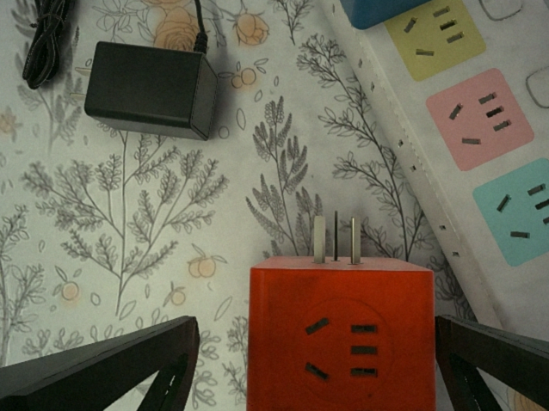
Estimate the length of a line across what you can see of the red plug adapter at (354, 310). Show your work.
Physical size ≈ 5.7 cm
Opposite edges: (248, 310), (434, 310)
Apparent size = 434 − 248 = 186 px
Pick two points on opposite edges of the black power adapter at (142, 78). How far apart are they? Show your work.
Physical size ≈ 6.7 cm
Opposite edges: (74, 70), (217, 88)
Apparent size = √((217 − 74)² + (88 − 70)²) = 144 px
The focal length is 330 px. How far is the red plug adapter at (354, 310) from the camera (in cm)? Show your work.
Depth = focal length × physical size ÷ apparent size = 330 × 5.7 ÷ 186 = 10.1 cm
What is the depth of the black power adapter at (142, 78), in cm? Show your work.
Depth = focal length × physical size ÷ apparent size = 330 × 6.7 ÷ 144 = 15.4 cm
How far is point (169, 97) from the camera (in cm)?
14.5
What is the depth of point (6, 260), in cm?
16.8
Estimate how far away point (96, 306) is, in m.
0.164
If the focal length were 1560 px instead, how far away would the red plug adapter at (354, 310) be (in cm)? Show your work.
Depth = focal length × physical size ÷ apparent size = 1560 × 5.7 ÷ 186 = 47.8 cm
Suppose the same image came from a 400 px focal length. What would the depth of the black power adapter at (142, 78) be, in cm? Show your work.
Depth = focal length × physical size ÷ apparent size = 400 × 6.7 ÷ 144 = 18.6 cm
